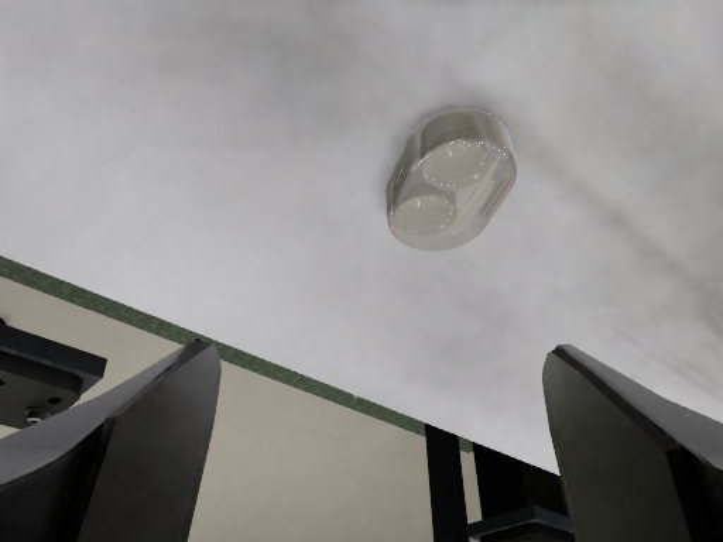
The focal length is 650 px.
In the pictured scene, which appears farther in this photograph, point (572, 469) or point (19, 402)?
point (19, 402)

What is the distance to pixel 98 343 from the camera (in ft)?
5.30

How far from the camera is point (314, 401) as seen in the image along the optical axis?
189.5 centimetres

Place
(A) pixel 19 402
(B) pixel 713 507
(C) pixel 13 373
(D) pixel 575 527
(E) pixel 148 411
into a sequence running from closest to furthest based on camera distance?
(B) pixel 713 507 → (E) pixel 148 411 → (D) pixel 575 527 → (C) pixel 13 373 → (A) pixel 19 402

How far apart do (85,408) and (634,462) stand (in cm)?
8.4

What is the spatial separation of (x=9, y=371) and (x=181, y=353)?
24.6cm

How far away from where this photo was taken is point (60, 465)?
8.2 centimetres

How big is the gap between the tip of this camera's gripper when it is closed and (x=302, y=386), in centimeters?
170.2

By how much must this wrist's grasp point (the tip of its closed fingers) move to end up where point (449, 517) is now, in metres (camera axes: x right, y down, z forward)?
(0.196, 0.542, 1.320)

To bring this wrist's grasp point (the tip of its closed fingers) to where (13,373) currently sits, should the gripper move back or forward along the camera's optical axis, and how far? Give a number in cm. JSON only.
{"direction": "forward", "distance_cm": 18.9}

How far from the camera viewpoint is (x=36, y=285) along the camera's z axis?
4.627 feet

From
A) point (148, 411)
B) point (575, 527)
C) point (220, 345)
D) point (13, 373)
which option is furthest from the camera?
point (220, 345)

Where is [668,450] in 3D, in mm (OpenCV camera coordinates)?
(41, 24, 86)

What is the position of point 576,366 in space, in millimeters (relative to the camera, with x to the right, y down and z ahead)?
(41, 18, 124)

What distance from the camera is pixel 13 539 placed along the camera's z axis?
2.85 inches

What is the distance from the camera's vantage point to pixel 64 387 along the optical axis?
0.35 meters

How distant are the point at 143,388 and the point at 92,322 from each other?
5.091 feet

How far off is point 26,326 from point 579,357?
1.66 metres

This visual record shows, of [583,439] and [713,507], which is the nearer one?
[713,507]

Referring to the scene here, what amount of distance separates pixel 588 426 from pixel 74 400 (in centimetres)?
31.5

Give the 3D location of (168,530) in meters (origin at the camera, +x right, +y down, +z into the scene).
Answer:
(-0.035, 0.047, 0.117)

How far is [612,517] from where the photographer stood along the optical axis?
0.11 m

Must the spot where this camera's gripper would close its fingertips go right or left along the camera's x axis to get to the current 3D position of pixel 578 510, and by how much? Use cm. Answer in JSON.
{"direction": "right", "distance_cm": 3.8}

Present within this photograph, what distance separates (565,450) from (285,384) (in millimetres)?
1717

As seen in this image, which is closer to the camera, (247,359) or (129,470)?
(129,470)

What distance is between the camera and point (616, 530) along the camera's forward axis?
10.5 cm

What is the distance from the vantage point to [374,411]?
1.95 meters
